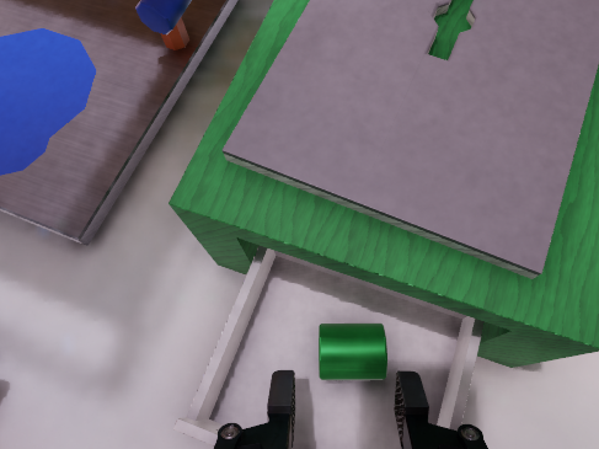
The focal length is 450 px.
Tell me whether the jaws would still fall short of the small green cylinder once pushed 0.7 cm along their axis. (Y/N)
Y.

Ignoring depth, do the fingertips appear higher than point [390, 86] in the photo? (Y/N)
N.

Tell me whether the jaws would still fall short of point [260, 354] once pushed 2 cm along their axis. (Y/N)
Y.

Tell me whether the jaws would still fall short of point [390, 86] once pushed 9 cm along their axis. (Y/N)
N.

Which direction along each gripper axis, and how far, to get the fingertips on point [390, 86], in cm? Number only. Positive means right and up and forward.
1.6, 10.5, 3.9

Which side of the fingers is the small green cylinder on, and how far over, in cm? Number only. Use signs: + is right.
0.3

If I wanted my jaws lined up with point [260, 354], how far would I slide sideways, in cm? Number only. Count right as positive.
-3.6

